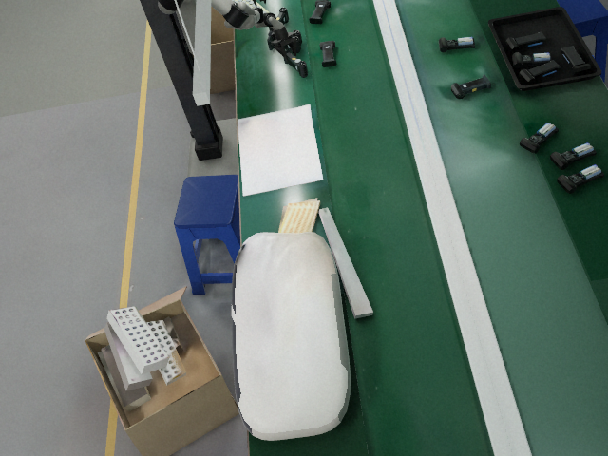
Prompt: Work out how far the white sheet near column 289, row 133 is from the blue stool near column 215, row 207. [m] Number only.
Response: 0.47

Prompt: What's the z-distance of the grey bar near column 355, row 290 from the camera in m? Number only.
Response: 2.21

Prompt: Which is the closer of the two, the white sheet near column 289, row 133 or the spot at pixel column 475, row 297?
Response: spot at pixel column 475, row 297

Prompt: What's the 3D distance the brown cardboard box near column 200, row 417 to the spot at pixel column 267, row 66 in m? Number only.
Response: 1.58

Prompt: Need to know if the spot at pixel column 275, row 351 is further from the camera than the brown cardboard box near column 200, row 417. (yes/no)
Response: No

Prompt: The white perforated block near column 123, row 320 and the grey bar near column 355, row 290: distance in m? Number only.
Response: 1.00

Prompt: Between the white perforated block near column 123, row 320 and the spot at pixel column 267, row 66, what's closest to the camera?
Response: white perforated block near column 123, row 320

